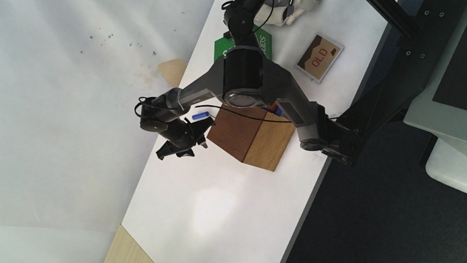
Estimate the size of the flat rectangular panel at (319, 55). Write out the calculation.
True size ≈ 11.5 cm
Edges: (307, 74), (330, 39)
Apparent size = √((330 − 307)² + (74 − 39)²) = 42 px
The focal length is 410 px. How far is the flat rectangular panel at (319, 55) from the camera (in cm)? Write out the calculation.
Distance = focal length × true size ÷ apparent size = 410 × 11.5 ÷ 42 = 112.3 cm
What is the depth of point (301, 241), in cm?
193.0
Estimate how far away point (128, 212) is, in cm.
163.2
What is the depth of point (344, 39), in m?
1.12
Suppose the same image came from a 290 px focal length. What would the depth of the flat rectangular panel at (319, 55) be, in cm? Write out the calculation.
Distance = focal length × true size ÷ apparent size = 290 × 11.5 ÷ 42 = 79.4 cm
